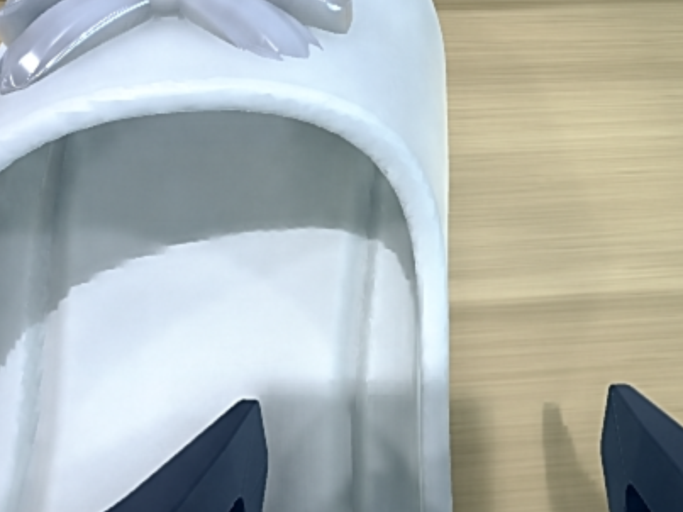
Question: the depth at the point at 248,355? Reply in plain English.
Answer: Maybe 138mm.

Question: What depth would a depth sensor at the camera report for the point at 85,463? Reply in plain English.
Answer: 128mm, roughly.

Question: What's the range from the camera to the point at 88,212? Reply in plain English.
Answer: That's 154mm.

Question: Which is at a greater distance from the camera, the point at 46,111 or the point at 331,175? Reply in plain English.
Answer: I think the point at 331,175.

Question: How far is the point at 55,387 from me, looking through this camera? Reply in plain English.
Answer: Looks like 136mm.

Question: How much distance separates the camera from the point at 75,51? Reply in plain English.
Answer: 106mm, roughly.

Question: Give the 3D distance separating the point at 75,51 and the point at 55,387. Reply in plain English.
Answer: My estimate is 62mm.

